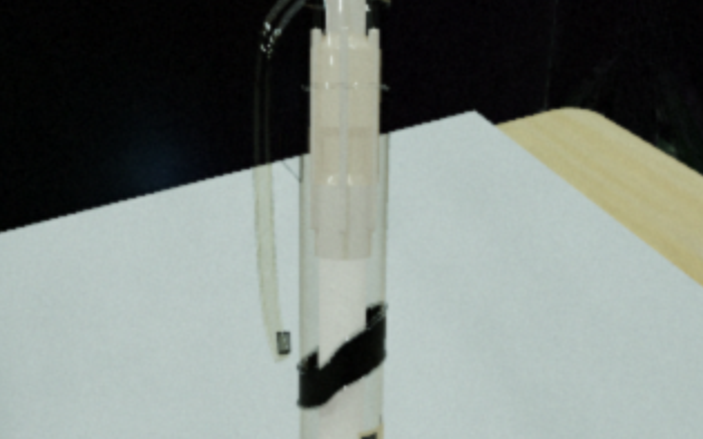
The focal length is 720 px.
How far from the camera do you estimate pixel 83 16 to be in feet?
4.113

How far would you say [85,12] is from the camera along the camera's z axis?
124.8 centimetres

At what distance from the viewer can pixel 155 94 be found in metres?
1.361

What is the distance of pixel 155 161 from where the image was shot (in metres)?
1.427

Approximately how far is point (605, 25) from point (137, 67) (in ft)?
3.768

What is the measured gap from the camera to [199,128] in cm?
142.2

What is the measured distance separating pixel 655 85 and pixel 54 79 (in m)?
1.157

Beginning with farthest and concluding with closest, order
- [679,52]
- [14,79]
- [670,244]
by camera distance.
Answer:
1. [679,52]
2. [14,79]
3. [670,244]

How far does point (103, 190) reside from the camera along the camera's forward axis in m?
1.440

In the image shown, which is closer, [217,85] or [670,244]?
[670,244]

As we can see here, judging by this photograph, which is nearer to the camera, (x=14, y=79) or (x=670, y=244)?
(x=670, y=244)

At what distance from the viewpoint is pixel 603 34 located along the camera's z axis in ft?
5.900

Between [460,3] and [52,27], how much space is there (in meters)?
0.824

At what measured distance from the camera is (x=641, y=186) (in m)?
0.479

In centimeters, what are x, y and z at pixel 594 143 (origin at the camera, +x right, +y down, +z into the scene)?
(17.8, -5.6, 53.1)

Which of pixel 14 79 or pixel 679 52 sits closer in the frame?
pixel 14 79

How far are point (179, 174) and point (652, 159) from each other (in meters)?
1.112

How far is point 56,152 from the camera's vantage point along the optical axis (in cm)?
136.8

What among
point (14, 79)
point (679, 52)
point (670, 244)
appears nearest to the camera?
point (670, 244)

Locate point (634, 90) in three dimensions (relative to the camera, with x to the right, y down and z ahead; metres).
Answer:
(0.567, -0.261, 1.453)

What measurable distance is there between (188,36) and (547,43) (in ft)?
2.844

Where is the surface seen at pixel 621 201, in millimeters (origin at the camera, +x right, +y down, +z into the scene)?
(173, -12, 467)

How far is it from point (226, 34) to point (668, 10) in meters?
0.852
